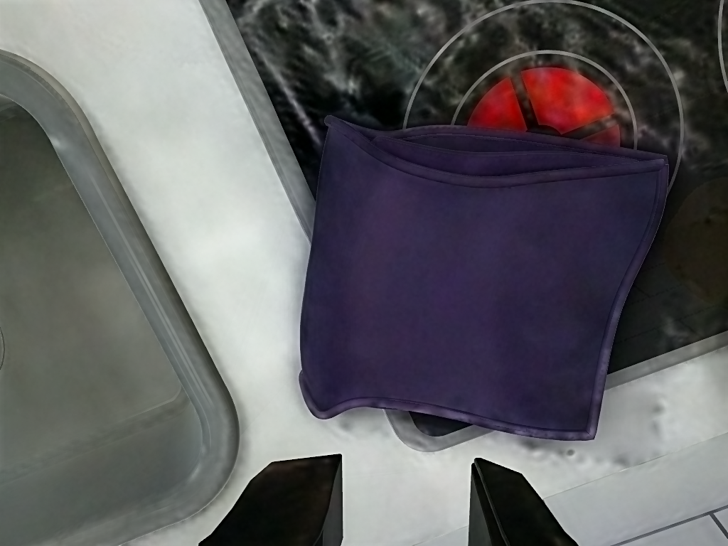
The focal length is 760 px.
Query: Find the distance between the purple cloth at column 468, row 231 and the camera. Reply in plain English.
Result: 23.7 centimetres from the camera.
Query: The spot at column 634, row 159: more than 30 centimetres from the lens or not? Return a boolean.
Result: False
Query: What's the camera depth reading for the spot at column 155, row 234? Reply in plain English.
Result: That's 25.4 centimetres.
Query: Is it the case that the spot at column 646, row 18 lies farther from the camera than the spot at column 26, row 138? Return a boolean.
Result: False
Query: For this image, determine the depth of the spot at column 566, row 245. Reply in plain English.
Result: Estimated at 24.2 centimetres.
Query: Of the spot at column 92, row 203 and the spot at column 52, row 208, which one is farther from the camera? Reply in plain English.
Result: The spot at column 52, row 208, I'd say.
